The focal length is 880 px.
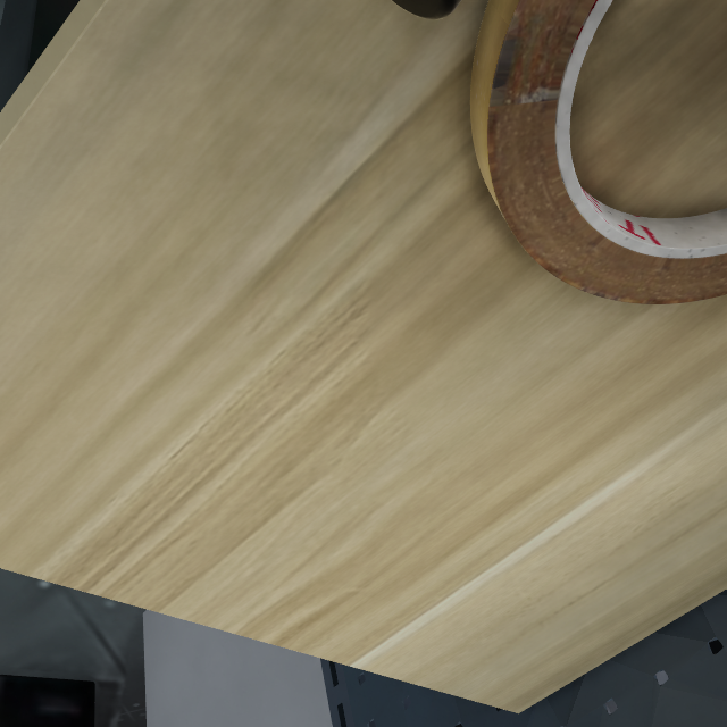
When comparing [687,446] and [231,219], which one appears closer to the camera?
[231,219]

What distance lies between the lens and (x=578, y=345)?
0.720 ft

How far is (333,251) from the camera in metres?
0.183

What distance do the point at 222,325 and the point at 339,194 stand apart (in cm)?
4.0

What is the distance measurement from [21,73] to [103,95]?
22.1 cm

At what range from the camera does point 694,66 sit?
0.170 metres

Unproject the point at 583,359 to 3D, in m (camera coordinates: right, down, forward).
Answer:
(0.056, -0.001, 0.223)

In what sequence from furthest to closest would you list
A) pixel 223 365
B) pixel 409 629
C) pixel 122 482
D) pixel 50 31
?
pixel 50 31 > pixel 409 629 > pixel 122 482 > pixel 223 365

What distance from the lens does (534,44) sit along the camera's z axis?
0.147 m

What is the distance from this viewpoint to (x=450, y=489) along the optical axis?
0.821 feet

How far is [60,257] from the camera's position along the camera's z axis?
17.1 cm

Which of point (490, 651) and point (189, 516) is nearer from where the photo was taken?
point (189, 516)

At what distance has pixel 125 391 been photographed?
0.198 meters

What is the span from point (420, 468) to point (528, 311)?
0.190 feet

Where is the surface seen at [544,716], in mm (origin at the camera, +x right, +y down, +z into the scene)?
(77, 150, 372)

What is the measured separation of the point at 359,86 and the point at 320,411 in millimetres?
85

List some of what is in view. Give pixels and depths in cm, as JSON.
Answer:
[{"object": "tan brown tape", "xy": [603, 248], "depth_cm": 18.2}]

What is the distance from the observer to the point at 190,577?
254 mm
